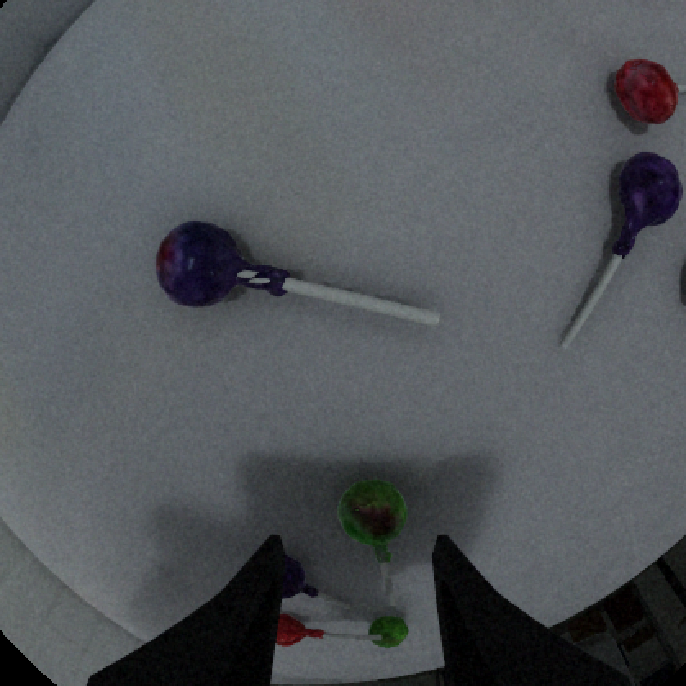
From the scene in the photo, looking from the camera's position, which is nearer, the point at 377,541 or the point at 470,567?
the point at 470,567

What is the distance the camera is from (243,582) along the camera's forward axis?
0.216 feet

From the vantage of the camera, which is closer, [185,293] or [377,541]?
[185,293]

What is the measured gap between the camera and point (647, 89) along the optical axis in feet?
0.16

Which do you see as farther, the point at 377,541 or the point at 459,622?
the point at 377,541

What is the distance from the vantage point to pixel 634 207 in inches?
2.83

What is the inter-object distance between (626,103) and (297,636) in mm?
331

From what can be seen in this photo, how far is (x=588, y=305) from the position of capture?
92 mm

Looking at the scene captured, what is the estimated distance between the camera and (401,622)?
6.36 inches

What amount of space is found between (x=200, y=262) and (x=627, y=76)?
0.16 metres

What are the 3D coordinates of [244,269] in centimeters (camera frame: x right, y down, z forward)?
(-2.7, -2.0, 8.4)

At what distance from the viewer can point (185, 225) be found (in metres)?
0.08

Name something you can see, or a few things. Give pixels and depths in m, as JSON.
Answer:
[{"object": "green lollipop", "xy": [362, 509], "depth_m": 0.106}, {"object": "red lollipop", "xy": [657, 100], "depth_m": 0.050}, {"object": "purple lollipop", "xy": [203, 266], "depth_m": 0.079}]

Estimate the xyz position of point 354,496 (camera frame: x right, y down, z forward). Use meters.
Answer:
(0.004, 0.056, 0.111)

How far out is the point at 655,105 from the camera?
0.171ft

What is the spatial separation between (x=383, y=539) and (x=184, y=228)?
4.78 inches

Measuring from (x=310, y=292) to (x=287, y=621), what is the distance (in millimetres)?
224

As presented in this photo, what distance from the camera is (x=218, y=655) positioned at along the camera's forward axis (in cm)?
4.1
